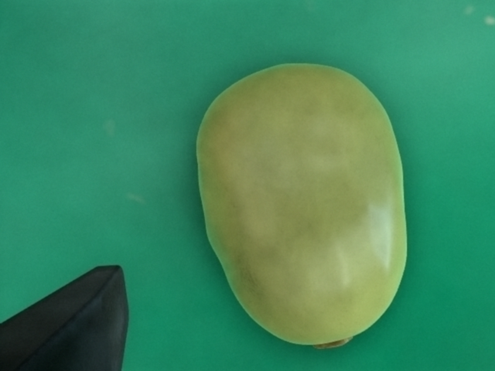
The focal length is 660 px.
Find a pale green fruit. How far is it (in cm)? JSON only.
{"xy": [298, 203], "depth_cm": 12.4}
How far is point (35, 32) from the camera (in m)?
0.167
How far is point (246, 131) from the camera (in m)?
0.128
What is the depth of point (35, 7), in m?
0.168
